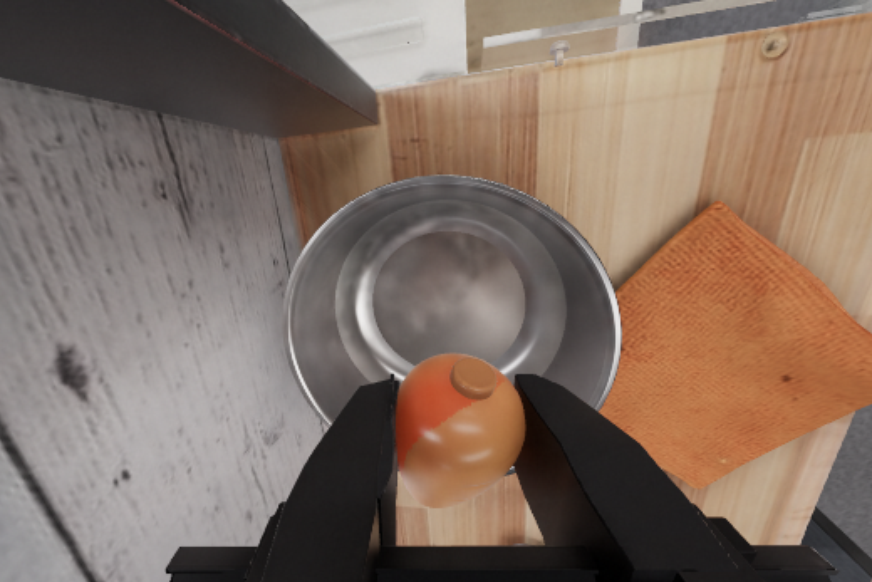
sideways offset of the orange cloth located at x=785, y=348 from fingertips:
138 millimeters right.
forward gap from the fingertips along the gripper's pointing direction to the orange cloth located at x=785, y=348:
44 millimeters.
